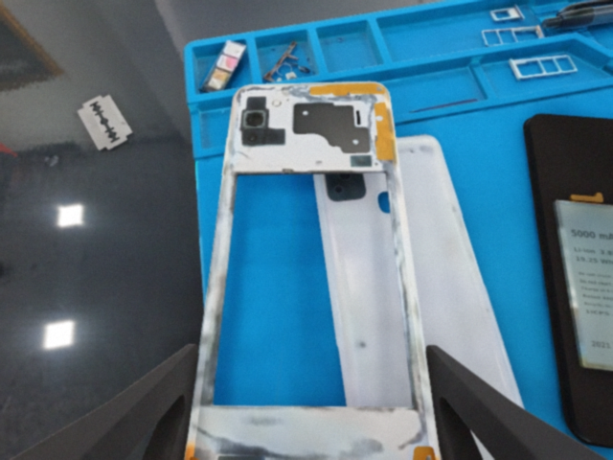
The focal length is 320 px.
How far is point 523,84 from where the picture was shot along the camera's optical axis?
19.8 centimetres

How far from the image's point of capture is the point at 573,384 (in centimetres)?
13.2

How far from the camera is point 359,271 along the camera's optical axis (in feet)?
0.505

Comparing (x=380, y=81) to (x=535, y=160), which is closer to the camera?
(x=535, y=160)

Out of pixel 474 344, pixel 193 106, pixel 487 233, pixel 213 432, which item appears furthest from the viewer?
pixel 193 106

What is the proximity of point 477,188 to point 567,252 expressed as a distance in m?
0.050

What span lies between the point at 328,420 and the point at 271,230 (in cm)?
9.5

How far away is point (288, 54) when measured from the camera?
0.210 meters

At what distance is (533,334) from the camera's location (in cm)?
14.6

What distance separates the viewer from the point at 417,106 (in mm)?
194

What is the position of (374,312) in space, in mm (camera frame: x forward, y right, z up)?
(147, 31, -38)

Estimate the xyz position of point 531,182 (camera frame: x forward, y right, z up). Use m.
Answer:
(0.171, 0.119, 0.025)

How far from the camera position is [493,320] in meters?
0.146

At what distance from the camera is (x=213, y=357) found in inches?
4.13

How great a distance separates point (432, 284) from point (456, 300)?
12 mm

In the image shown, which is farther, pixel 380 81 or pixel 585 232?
pixel 380 81

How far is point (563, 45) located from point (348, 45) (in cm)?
13.4
